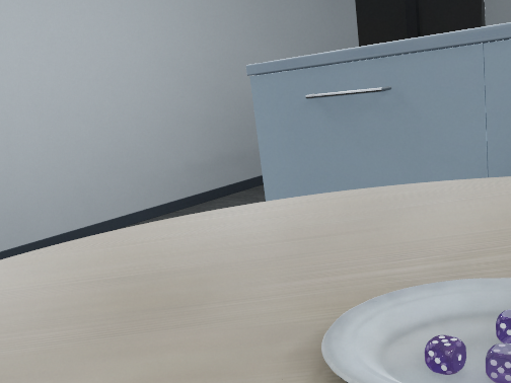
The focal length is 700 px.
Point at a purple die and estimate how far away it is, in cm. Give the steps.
Position in the image: (447, 349)
Edge pixels: (425, 355), (466, 355)
Size in the image = 466 − 425 = 41 px
Physical size ≈ 1.8 cm
Depth = focal length × physical size ÷ size in the image = 700 × 1.8 ÷ 41 = 30.7 cm
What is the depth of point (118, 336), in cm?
43.7
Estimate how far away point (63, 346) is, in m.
0.44
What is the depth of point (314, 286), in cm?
47.3
